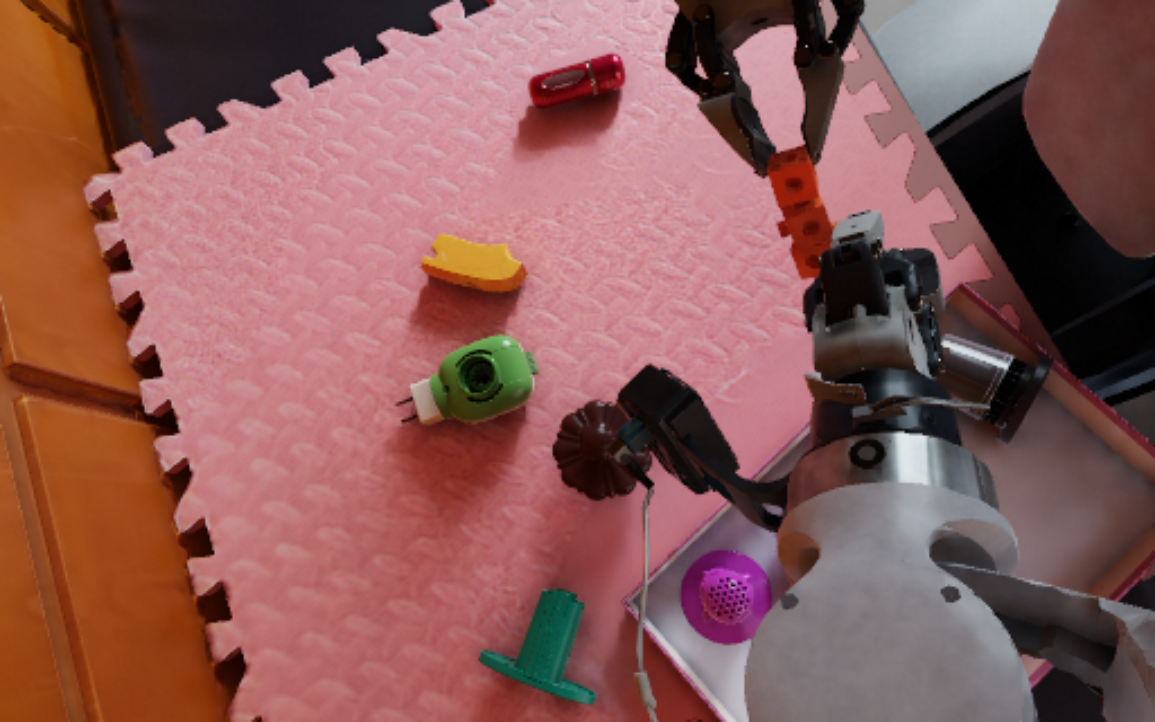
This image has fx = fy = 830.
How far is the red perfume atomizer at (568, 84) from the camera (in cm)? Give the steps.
Actual span ≈ 4.8 cm
Edges: (530, 95), (593, 77)
Apparent span = √((593 - 530)² + (95 - 77)²) = 66 px
Distance from the camera = focal length × actual span / apparent span = 830 × 4.8 / 66 = 60.4 cm
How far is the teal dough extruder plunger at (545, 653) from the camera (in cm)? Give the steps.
Actual span ≈ 6.0 cm
Edges: (533, 687), (569, 591)
Apparent span = √((569 - 533)² + (687 - 591)²) = 103 px
Distance from the camera = focal length × actual span / apparent span = 830 × 6.0 / 103 = 48.3 cm
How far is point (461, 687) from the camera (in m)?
0.540
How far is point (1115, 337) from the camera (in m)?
0.939
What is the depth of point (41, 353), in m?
0.532
